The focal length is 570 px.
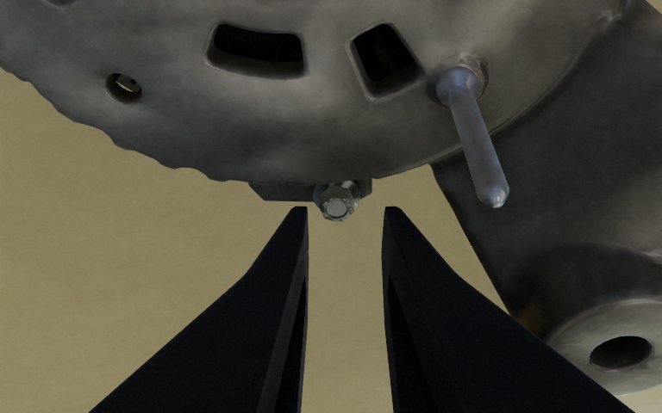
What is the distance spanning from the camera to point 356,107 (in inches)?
3.81

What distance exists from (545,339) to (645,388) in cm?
2.6

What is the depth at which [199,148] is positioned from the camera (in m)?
0.105

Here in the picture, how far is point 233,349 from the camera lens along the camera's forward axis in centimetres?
6.8

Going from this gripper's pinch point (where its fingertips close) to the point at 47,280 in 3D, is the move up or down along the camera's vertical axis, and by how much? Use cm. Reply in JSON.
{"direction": "down", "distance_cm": 3.6}

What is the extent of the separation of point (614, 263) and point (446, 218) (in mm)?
187

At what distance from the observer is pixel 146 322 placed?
1.100 feet

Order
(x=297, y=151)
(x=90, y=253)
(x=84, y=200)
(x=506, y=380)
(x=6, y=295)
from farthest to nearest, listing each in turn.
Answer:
(x=6, y=295) > (x=90, y=253) > (x=84, y=200) > (x=297, y=151) > (x=506, y=380)

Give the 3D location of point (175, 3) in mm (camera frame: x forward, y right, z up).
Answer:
(86, -24, 31)

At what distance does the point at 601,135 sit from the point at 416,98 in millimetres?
30

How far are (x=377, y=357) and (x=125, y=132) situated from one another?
284mm

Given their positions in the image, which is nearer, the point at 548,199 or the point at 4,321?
the point at 548,199

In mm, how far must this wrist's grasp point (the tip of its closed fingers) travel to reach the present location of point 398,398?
37

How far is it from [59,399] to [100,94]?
0.361m

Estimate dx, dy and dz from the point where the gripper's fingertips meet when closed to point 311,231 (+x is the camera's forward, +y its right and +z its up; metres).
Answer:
(0.164, -0.013, -0.008)

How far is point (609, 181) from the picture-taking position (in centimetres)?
9.3

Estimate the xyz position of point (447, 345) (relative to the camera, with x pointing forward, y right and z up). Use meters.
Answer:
(0.069, 0.014, -0.017)

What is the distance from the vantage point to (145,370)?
6.4 centimetres

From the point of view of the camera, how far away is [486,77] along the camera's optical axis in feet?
0.309

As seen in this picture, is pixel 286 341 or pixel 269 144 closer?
pixel 286 341

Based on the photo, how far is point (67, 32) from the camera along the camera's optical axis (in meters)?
0.089

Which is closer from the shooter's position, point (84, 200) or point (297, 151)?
point (297, 151)

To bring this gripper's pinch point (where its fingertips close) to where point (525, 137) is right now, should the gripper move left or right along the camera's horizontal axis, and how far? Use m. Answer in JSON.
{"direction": "right", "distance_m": 0.031}

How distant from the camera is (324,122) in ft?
0.325

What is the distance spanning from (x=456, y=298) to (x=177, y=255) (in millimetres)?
241

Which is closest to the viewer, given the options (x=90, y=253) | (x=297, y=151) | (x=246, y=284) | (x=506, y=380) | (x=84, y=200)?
(x=506, y=380)

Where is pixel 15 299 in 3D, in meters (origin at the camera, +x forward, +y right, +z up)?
(0.323, -0.180, -0.053)
